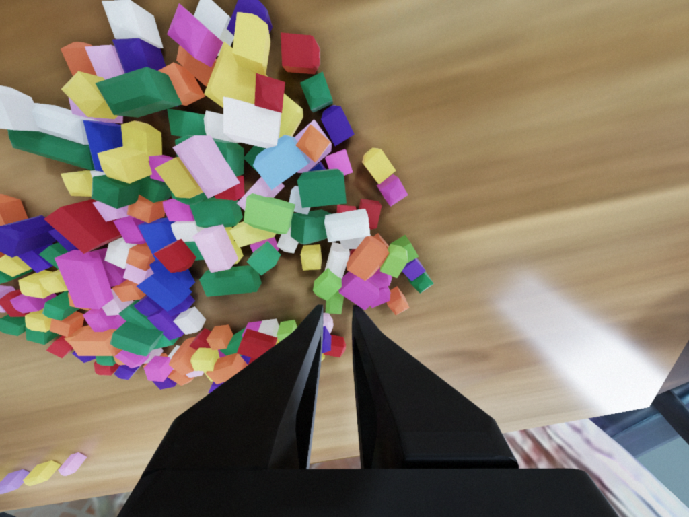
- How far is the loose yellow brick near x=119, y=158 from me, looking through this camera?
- roughly 7.7cm
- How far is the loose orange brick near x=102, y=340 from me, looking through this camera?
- roughly 11.2cm
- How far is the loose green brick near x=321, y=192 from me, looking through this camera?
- roughly 8.4cm
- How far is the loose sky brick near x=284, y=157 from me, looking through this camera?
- roughly 8.0cm
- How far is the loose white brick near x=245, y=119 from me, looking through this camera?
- roughly 7.3cm
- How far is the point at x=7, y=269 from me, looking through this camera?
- roughly 10.1cm
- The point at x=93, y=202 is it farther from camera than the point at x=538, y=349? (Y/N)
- N
